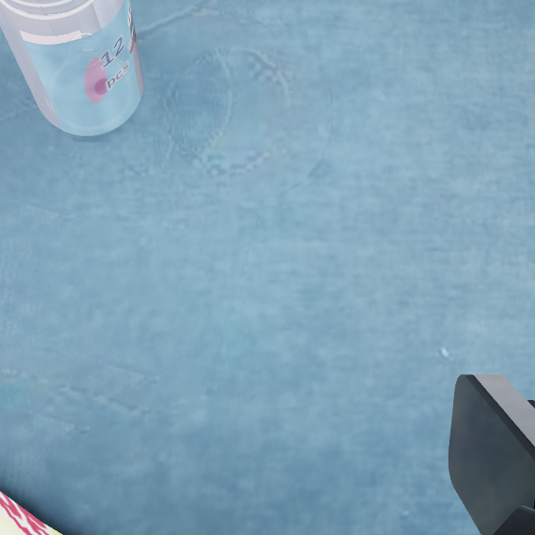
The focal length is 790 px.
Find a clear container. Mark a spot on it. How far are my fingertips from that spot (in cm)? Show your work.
Where the fingertips would meet: pixel (219, 411), depth ≈ 15.3 cm
Clear container: pixel (61, 29), depth ≈ 30.0 cm
Ahead = object depth - fingertip depth = 30.0 - 15.3 = 14.7 cm
Right of the fingertips ≈ -5.5 cm
Down from the fingertips ≈ -13.3 cm
Total distance = sqrt(ahead^2 + right^2 + down^2) = sqrt(14.7^2 + (-5.5)^2 + (-13.3)^2) = 20.6 cm
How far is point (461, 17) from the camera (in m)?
0.40
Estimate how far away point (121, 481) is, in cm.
36.9
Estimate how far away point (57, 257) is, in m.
0.39
